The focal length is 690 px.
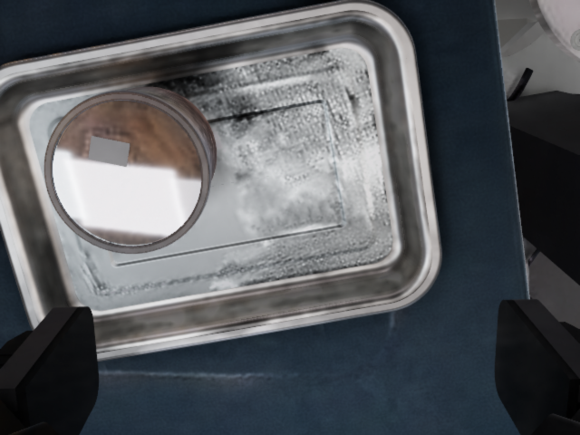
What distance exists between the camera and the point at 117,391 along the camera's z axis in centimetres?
45.3

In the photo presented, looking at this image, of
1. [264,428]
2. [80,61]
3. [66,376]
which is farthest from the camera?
[264,428]

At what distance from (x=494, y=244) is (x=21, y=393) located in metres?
0.362

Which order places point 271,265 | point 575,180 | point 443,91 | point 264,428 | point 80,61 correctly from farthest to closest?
point 575,180
point 264,428
point 271,265
point 443,91
point 80,61

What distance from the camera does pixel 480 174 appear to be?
41.7 centimetres

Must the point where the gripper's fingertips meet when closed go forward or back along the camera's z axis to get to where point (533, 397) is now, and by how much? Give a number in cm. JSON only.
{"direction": "back", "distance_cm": 2.8}

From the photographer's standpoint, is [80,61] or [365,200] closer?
[80,61]

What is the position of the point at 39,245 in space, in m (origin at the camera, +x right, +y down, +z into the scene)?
(-0.151, 0.017, 0.416)

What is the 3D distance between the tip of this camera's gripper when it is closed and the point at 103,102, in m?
0.220

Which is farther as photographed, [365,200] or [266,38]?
[365,200]

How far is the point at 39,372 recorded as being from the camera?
11.4cm

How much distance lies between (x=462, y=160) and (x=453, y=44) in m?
0.068

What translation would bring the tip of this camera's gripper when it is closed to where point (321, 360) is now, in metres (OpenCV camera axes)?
(0.019, 0.067, 0.296)

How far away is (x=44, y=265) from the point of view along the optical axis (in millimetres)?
419

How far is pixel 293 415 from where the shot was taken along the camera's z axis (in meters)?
0.459

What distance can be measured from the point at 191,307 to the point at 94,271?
0.064 meters

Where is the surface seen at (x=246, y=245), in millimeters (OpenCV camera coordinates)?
(-27, 17, 426)

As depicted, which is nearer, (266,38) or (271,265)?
(266,38)

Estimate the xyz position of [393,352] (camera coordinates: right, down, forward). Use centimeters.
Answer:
(6.7, 8.8, 44.7)

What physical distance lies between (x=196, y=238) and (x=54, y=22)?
14.9 centimetres

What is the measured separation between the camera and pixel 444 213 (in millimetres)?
423

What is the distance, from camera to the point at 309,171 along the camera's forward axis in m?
0.415

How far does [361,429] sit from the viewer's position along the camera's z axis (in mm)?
462

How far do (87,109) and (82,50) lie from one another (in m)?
0.057

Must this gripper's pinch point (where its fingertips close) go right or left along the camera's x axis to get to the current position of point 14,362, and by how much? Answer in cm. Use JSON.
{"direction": "left", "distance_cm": 4.8}

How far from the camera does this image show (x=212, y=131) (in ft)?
1.318

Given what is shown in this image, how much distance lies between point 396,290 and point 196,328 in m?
0.124
